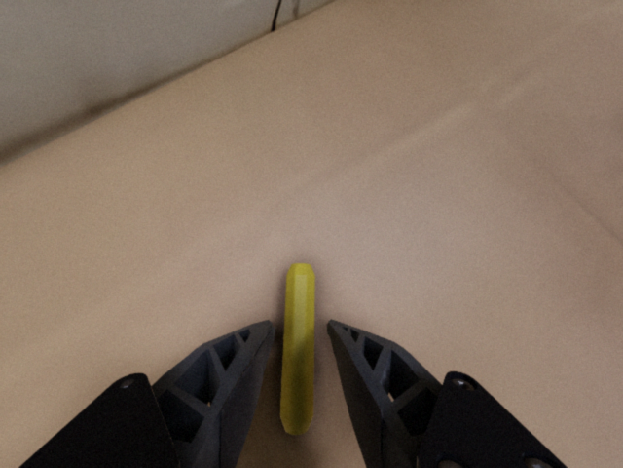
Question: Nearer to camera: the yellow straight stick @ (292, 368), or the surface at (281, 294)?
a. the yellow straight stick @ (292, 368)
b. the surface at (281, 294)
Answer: a. the yellow straight stick @ (292, 368)

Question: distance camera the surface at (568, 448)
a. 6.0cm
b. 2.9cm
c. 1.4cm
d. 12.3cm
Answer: d. 12.3cm

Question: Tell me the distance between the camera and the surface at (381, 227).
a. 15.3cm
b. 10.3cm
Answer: a. 15.3cm

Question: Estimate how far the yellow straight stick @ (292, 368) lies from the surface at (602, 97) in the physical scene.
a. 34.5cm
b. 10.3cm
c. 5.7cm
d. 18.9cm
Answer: a. 34.5cm

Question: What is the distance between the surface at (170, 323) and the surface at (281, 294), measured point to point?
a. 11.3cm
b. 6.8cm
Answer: b. 6.8cm

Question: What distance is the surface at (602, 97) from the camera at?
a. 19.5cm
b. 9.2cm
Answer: a. 19.5cm

